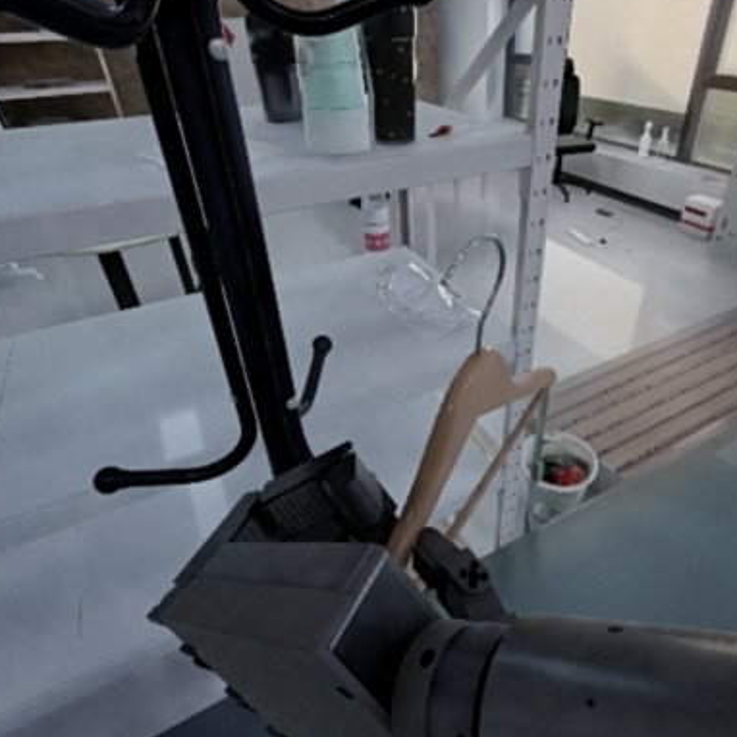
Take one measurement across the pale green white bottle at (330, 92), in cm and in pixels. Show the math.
Real size ≈ 10.3 cm
Endpoints: (303, 96), (372, 88)
Apparent size = sqrt((372 - 303)^2 + (96 - 88)^2) = 69 px
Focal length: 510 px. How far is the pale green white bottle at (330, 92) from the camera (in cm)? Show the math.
Distance from the camera = focal length * real size / apparent size = 510 * 10.3 / 69 = 76.1 cm
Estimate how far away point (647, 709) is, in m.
0.10
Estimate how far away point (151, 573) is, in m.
1.13
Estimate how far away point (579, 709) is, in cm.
10.5
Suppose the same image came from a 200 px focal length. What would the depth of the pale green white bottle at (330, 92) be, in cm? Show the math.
Distance from the camera = focal length * real size / apparent size = 200 * 10.3 / 69 = 29.9 cm
